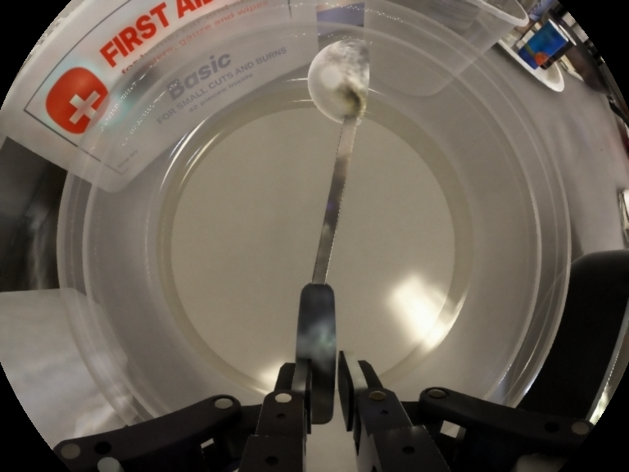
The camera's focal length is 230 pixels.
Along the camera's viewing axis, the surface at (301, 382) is 0.071 m out.
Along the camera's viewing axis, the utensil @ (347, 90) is 0.080 m out.
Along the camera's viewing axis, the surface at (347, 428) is 0.064 m out.
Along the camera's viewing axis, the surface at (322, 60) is 0.078 m out.
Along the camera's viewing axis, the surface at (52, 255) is 0.135 m out.
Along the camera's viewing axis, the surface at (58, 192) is 0.137 m out.
